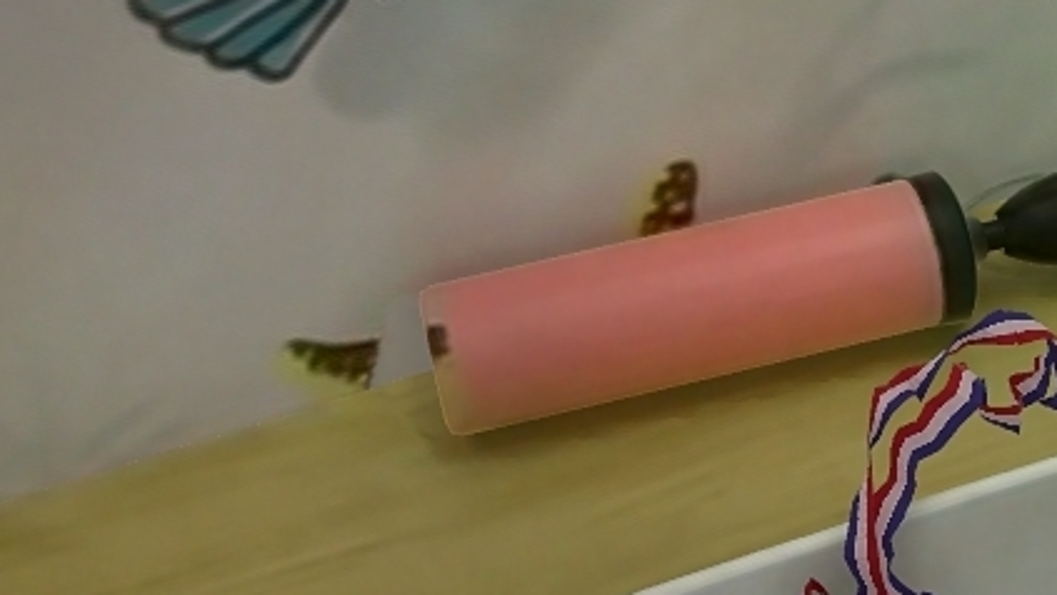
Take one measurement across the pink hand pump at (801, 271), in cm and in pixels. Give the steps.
Real size ≈ 4.8 cm
Edges: (786, 205), (820, 352)
Size in pixels = √((820 − 786)² + (352 − 205)²) = 151 px
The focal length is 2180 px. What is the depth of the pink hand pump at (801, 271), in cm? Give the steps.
Depth = focal length × real size / size in pixels = 2180 × 4.8 / 151 = 69.3 cm
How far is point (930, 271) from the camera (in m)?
0.696
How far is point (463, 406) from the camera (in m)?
0.679
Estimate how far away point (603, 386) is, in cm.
68.9
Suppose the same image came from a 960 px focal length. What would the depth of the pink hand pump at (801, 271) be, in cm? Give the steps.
Depth = focal length × real size / size in pixels = 960 × 4.8 / 151 = 30.5 cm
